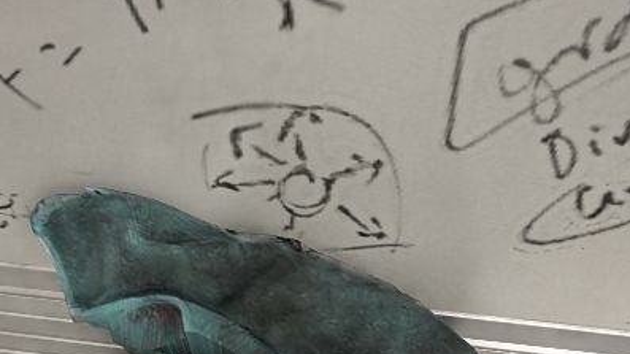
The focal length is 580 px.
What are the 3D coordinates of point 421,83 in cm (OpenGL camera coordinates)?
(4.2, 3.7, -24.3)

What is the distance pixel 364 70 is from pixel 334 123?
0.094ft

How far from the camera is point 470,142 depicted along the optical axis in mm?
260

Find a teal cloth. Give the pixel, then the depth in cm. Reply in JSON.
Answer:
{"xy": [127, 254], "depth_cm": 27.6}

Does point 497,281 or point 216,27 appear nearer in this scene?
point 216,27

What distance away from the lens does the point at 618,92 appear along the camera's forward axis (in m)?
0.239

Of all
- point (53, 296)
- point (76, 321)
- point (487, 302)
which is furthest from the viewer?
point (53, 296)

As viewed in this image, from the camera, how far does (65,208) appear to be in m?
0.291

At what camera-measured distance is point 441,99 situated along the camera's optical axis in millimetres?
247

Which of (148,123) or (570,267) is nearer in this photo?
(148,123)

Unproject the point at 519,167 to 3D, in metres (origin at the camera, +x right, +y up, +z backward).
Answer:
(0.091, 0.003, -0.267)

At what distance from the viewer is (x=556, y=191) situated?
0.900ft

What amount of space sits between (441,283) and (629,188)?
0.341ft

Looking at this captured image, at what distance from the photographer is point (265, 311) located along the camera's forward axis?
280 mm

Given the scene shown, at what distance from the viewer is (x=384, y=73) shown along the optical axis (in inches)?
9.49

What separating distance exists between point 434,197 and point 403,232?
0.028 metres

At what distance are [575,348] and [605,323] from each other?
1.03 inches

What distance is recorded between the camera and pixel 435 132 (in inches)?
10.16
